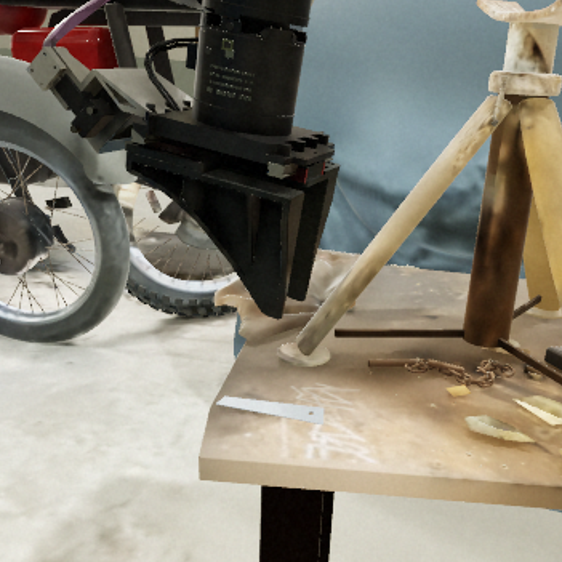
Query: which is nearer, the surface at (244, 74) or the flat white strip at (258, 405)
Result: the surface at (244, 74)
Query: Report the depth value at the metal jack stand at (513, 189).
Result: approx. 49.0cm
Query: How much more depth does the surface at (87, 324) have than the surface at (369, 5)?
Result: approx. 48.4cm
